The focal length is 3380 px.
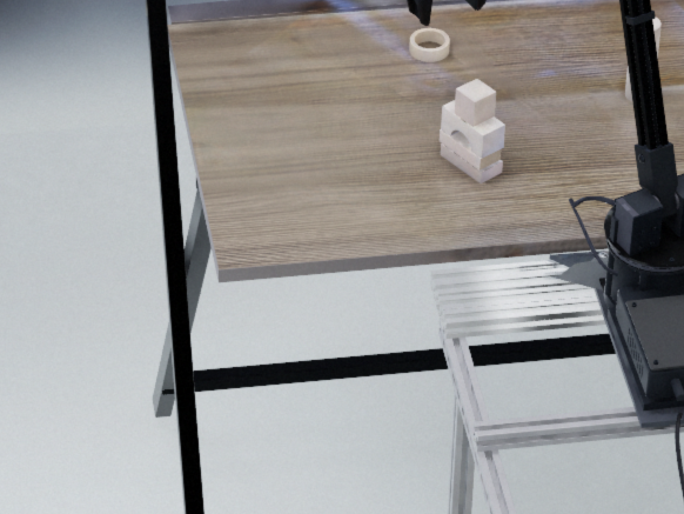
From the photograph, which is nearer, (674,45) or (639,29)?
(639,29)

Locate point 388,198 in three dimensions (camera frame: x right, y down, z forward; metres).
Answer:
(0.046, -0.058, 3.325)

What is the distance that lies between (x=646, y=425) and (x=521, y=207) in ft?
1.12

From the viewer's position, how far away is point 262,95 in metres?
3.45

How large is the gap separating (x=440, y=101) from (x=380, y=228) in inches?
8.59

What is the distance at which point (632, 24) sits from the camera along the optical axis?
303.6 cm

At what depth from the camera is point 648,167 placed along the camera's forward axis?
3094 mm

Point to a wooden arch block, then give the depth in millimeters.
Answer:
[485,139], 3316 millimeters

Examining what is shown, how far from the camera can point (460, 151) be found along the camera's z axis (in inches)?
131.89

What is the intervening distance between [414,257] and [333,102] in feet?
0.83

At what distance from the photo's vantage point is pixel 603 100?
3458mm

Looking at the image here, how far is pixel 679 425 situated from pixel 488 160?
40.9 cm

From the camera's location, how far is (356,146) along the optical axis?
338.9 cm

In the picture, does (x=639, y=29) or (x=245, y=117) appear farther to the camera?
(x=245, y=117)

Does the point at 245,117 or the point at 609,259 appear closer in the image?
the point at 609,259

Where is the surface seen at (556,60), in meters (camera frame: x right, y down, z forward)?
(0.223, -0.204, 3.511)

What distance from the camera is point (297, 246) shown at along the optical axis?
3264 millimetres

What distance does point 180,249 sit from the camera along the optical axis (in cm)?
355.5
